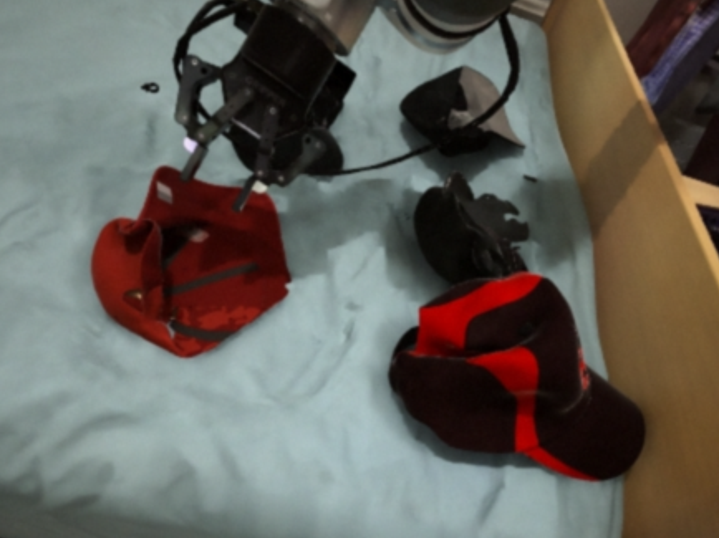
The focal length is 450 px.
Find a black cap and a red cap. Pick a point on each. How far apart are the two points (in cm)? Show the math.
Black cap: at (481, 244), depth ≈ 52.2 cm
Red cap: at (216, 265), depth ≈ 50.9 cm
Difference in the image plane ≈ 30.2 cm
Depth difference = 52.2 − 50.9 = 1.3 cm
Straight-line distance = √(difference in the image plane² + depth difference²) = √(30.2² + 1.3²) = 30.2 cm
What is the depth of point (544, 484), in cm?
44.0
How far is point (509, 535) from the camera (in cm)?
40.7
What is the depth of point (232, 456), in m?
0.39
